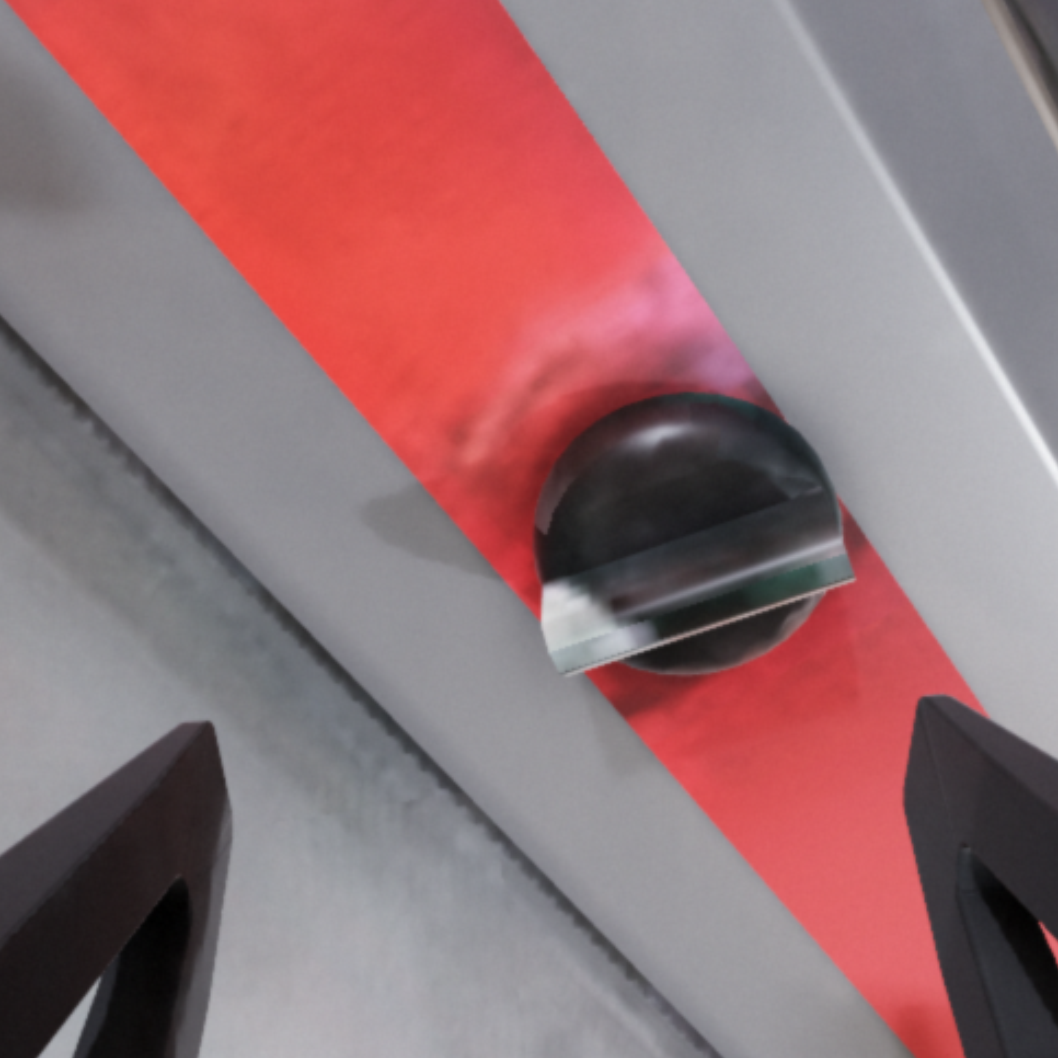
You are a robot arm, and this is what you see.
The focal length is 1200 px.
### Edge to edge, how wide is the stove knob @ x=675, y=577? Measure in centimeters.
Somewhere near 4.8 cm.

